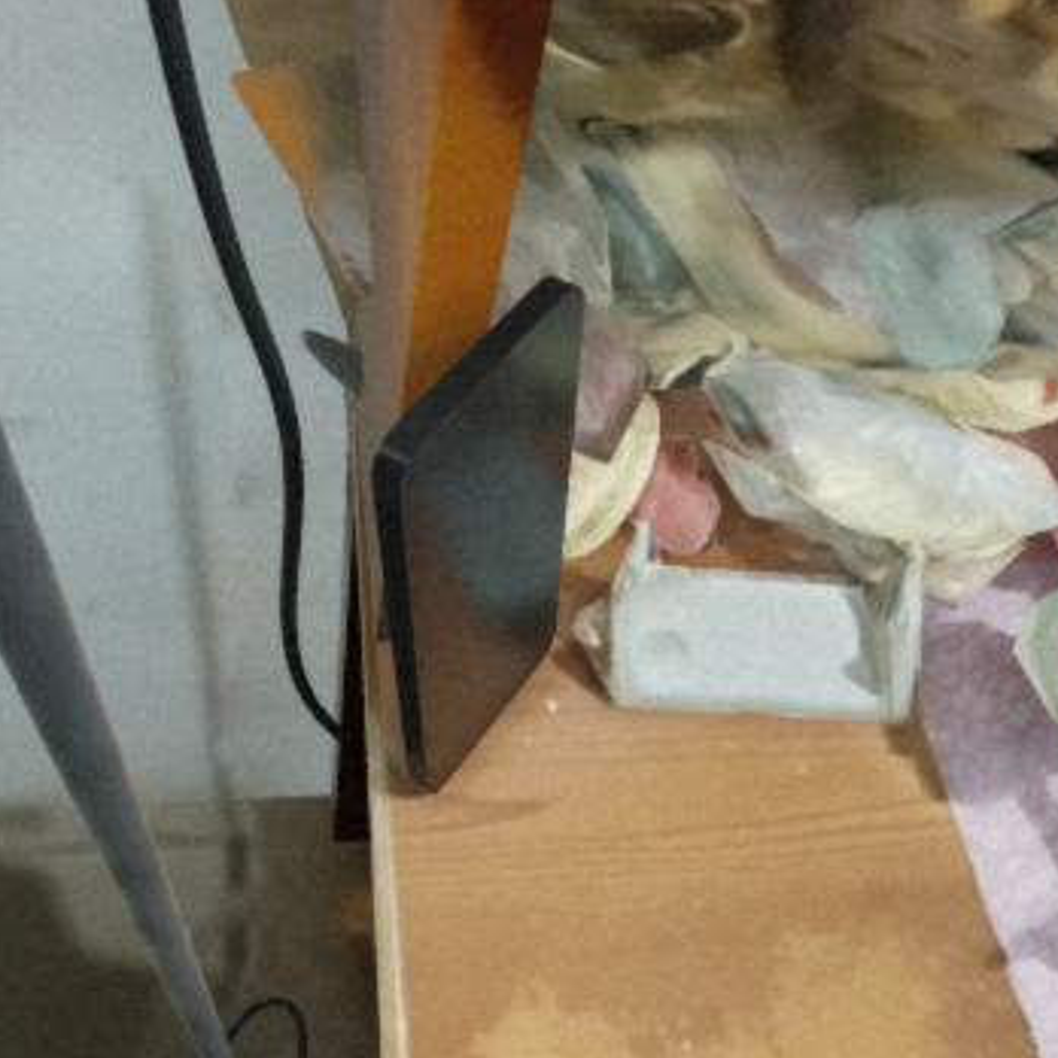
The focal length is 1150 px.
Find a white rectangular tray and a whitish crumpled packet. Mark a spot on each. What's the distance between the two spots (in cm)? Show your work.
White rectangular tray: pixel (694, 655), depth ~ 39.8 cm
Whitish crumpled packet: pixel (874, 466), depth ~ 38.9 cm
Gap across the image ~ 8.7 cm
Depth gap = 39.8 - 38.9 = 0.9 cm
Straight-line distance = sqrt(gap across the image**2 + depth gap**2) = sqrt(8.7**2 + 0.9**2) = 8.7 cm
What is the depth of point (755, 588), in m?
0.406
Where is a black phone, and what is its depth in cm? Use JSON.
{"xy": [448, 539], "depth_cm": 28.5}
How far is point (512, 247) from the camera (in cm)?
36.4
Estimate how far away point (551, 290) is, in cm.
27.3
